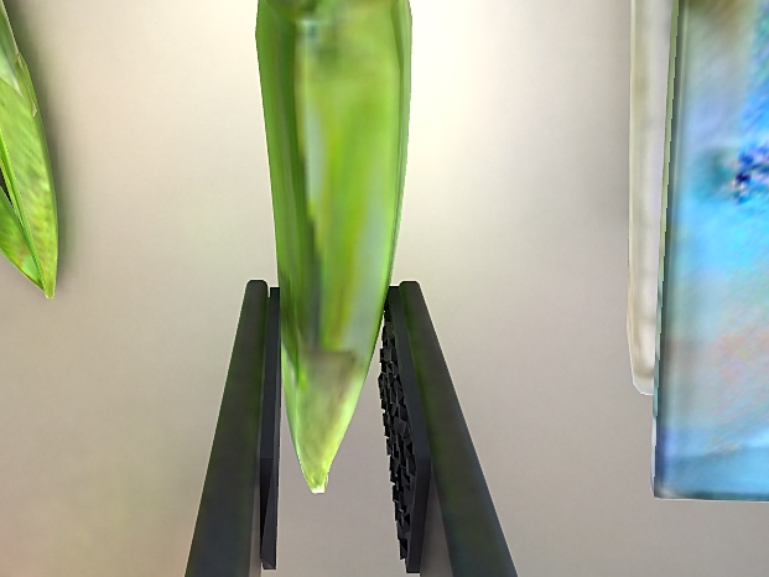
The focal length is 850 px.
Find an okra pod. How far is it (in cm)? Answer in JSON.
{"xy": [327, 118], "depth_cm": 12.5}
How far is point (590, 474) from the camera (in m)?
0.486
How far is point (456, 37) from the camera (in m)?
0.310
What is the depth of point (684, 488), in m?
0.288
